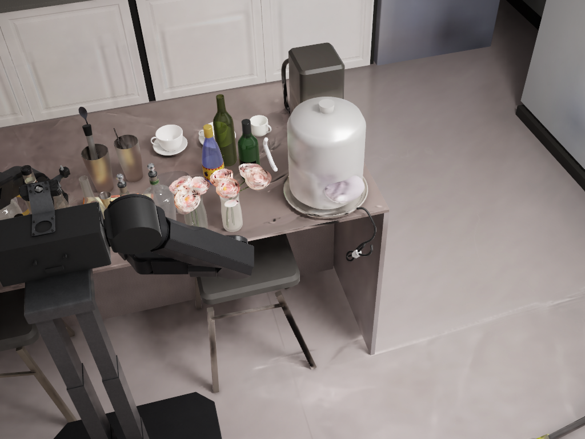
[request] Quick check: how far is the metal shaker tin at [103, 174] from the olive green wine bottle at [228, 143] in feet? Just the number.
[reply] 1.5
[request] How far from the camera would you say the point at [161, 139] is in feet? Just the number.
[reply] 8.5
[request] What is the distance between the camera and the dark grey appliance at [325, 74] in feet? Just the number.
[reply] 8.0
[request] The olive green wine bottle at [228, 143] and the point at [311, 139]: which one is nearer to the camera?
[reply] point at [311, 139]
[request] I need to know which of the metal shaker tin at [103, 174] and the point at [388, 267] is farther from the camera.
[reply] point at [388, 267]
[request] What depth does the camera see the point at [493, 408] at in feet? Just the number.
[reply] 9.0
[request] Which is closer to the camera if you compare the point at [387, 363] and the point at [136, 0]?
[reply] point at [387, 363]
